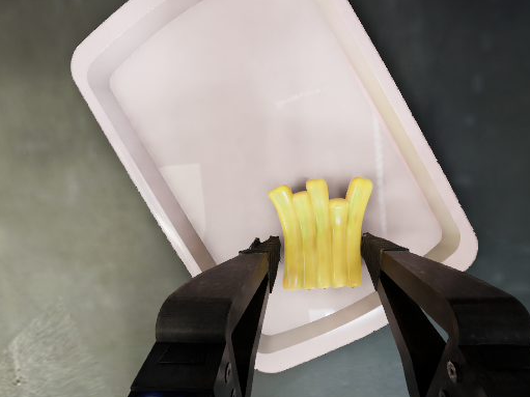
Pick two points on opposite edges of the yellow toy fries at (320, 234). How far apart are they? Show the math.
Real size ≈ 5.7 cm
Endpoints: (319, 178), (322, 287)
Apparent size = √((322 − 319)² + (287 − 178)²) = 109 px
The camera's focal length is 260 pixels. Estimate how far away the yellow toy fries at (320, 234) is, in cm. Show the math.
Depth = focal length × real size / apparent size = 260 × 5.7 / 109 = 13.6 cm
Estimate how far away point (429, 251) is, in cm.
15.4
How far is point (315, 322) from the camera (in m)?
0.157
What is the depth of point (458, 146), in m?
0.152
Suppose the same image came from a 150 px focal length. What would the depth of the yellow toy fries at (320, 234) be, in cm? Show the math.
Depth = focal length × real size / apparent size = 150 × 5.7 / 109 = 7.8 cm
